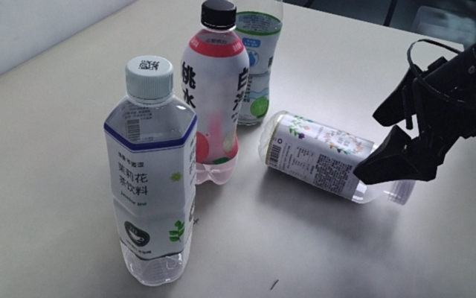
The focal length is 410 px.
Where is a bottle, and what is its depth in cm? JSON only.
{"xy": [309, 160], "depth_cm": 46.3}
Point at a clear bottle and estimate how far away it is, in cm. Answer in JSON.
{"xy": [140, 148], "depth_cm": 26.4}
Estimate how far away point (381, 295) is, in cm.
38.8
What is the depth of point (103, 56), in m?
0.695
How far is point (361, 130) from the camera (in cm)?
59.8
